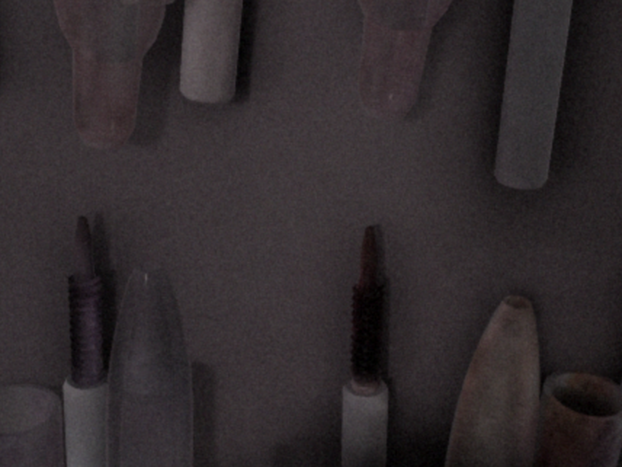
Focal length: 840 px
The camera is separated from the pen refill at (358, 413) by 106 millimeters.
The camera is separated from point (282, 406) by 114 millimeters.
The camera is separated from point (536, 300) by 106 millimeters.
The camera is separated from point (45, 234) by 103 millimeters.
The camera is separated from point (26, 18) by 93 millimeters.
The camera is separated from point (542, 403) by 105 millimeters.
